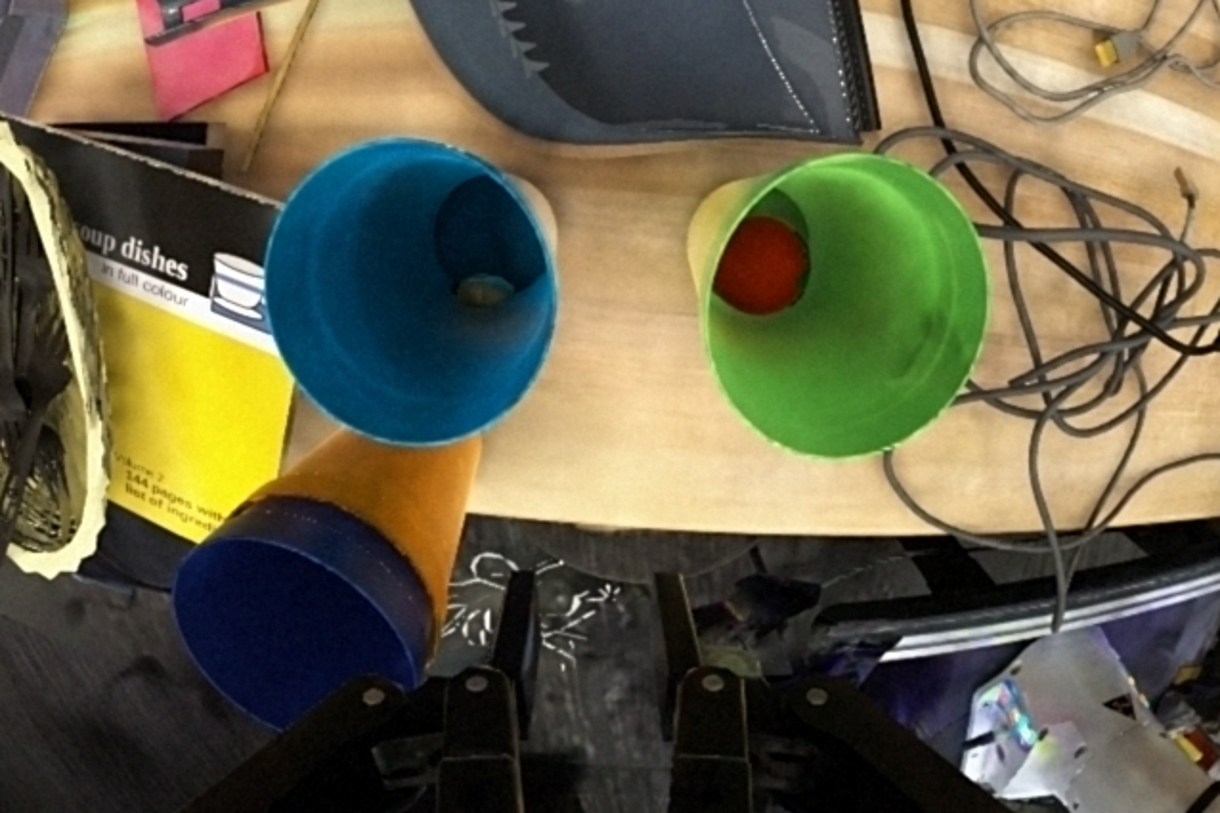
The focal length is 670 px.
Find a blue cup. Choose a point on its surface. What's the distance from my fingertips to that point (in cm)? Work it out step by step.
Where the fingertips would meet: pixel (594, 601), depth ≈ 15.5 cm
Blue cup: pixel (427, 226), depth ≈ 31.0 cm
Forward = object depth - fingertip depth = 31.0 - 15.5 = 15.5 cm
Right of the fingertips ≈ -7.9 cm
Down from the fingertips ≈ -11.7 cm
Straight-line distance = sqrt(forward^2 + right^2 + down^2) = sqrt(15.5^2 + (-7.9)^2 + (-11.7)^2) = 21.0 cm
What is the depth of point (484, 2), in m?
0.225
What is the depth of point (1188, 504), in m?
0.358
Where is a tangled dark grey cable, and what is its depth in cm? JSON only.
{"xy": [1052, 176], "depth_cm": 27.8}
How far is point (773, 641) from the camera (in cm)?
154.1
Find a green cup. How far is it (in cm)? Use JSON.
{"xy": [806, 372], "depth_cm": 24.2}
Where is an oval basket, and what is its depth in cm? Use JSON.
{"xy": [90, 461], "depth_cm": 23.3}
